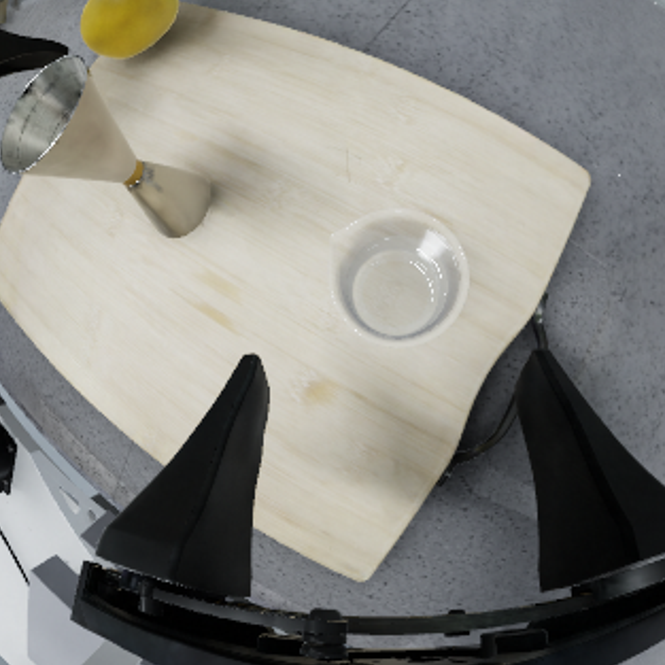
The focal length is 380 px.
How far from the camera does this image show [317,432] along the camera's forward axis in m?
0.192

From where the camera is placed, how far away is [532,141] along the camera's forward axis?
176 millimetres

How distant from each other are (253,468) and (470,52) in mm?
273

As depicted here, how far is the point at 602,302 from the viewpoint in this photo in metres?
0.189

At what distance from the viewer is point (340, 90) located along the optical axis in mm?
191

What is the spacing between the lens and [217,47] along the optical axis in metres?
0.203

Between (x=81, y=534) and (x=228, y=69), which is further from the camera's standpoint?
(x=81, y=534)

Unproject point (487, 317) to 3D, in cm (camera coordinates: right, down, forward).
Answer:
(7.7, -0.7, 18.0)

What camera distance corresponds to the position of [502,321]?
0.179 m

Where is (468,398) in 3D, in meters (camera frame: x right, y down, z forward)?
(0.067, 0.034, 0.182)

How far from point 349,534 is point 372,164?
0.653ft

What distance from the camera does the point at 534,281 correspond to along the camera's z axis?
177mm

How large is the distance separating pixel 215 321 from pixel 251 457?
10.6 cm

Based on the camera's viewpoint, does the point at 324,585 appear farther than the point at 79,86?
Yes

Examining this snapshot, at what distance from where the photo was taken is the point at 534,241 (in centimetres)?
17.7

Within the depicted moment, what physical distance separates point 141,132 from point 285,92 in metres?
0.101
